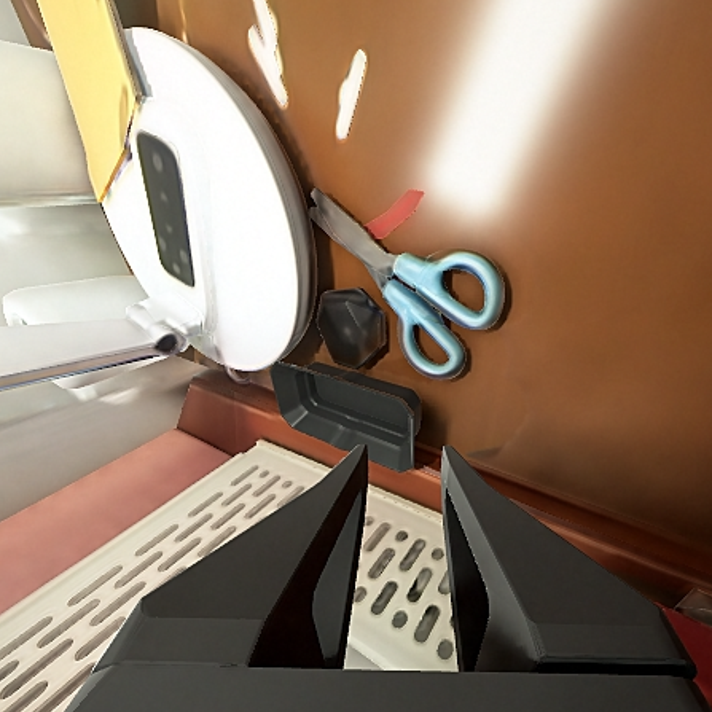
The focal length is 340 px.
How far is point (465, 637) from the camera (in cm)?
8.5
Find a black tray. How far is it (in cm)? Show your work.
Location: (330, 400)
Opposite edges: (333, 445), (356, 371)
Size in the image = sqrt((356 - 333)**2 + (445 - 371)**2) = 77 px
Real size ~ 5.4 cm
Distance from the camera = focal length * real size / size in the image = 340 * 5.4 / 77 = 23.8 cm
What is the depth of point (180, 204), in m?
0.177
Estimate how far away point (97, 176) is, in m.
0.208
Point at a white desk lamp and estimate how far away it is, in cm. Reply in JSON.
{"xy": [222, 233], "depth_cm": 18.1}
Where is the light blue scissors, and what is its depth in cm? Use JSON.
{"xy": [356, 242], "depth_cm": 17.0}
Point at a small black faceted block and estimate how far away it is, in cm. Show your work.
Location: (352, 336)
Opposite edges: (347, 288), (356, 369)
Size in the image = sqrt((356 - 347)**2 + (369 - 288)**2) = 81 px
Real size ~ 4.7 cm
Distance from the camera = focal length * real size / size in the image = 340 * 4.7 / 81 = 19.7 cm
